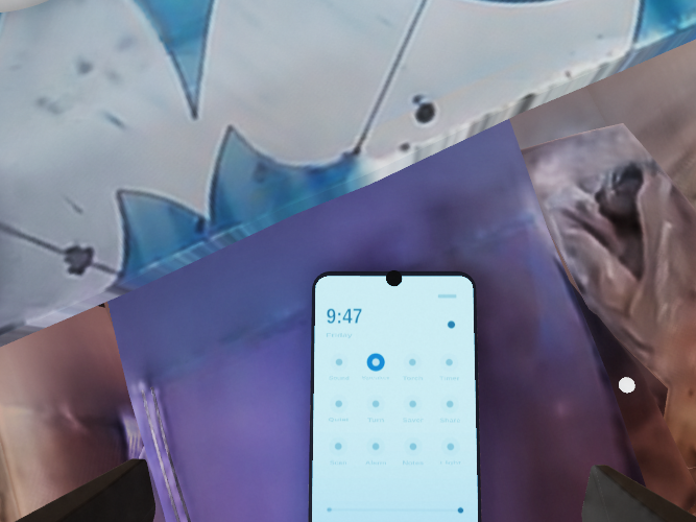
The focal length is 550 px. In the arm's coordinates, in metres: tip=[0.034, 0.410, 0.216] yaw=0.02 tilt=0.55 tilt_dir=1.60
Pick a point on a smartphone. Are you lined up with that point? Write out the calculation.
Smartphone: at (364, 394)
Where the gripper would land: (373, 430)
Offset right in the picture ≈ -0.004 m
Offset up in the picture ≈ 0.015 m
Picture right, in the arm's axes = (cos(yaw), sin(yaw)) = (cos(0.02), sin(0.02)) = (1.000, 0.020)
Picture up, in the arm's axes = (-sin(yaw), cos(yaw)) = (-0.020, 1.000)
Move = offset right * picture right + offset up * picture up = -0.004 * (1.000, 0.020) + 0.015 * (-0.020, 1.000) = (-0.004, 0.015) m
Goal = tip + move = (0.034, 0.410) + (-0.004, 0.015) = (0.030, 0.425) m
Distance to move = sqrt((-0.004)^2 + 0.015^2) = 0.016 m
Lined up (within 0.02 m)? 0.016 < 0.02, so yes
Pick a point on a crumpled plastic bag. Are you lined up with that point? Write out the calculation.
Crumpled plastic bag: at (639, 223)
Where the gripper would land: (373, 430)
Offset right in the picture ≈ 0.127 m
Offset up in the picture ≈ 0.095 m
Picture right, in the arm's axes = (cos(yaw), sin(yaw)) = (cos(0.02), sin(0.02)) = (1.000, 0.020)
Picture up, in the arm's axes = (-sin(yaw), cos(yaw)) = (-0.020, 1.000)
Move = offset right * picture right + offset up * picture up = 0.127 * (1.000, 0.020) + 0.095 * (-0.020, 1.000) = (0.125, 0.098) m
Goal = tip + move = (0.034, 0.410) + (0.125, 0.098) = (0.159, 0.508) m
Distance to move = sqrt(0.125^2 + 0.098^2) = 0.159 m
Lined up (within 0.02 m)? 0.159 >= 0.02, so no
